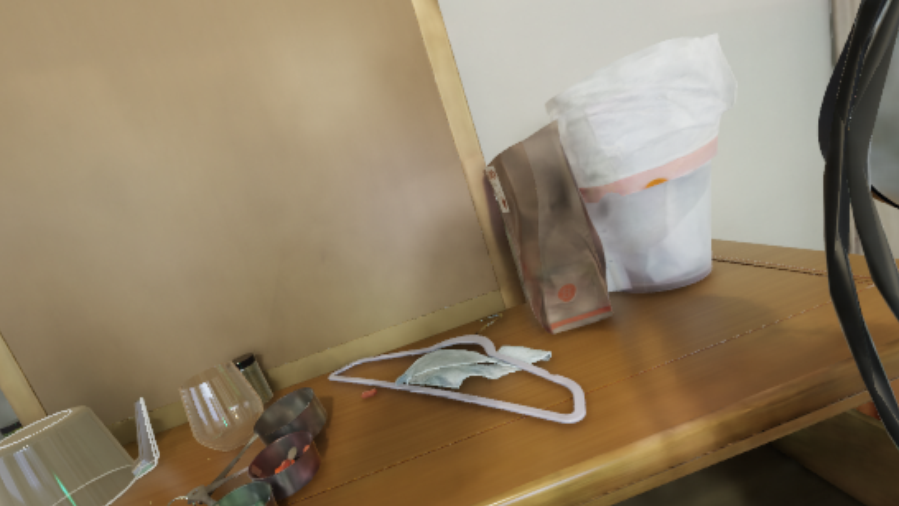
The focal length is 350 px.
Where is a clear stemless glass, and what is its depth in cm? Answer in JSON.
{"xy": [213, 426], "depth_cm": 46.8}
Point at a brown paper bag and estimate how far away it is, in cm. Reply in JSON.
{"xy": [526, 178], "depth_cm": 50.6}
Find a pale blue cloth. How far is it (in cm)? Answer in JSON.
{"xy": [435, 373], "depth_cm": 50.5}
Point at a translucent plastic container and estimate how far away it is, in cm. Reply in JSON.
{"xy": [18, 475], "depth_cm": 41.8}
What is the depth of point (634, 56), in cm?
43.8
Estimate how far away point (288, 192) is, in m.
0.605
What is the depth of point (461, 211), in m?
0.643
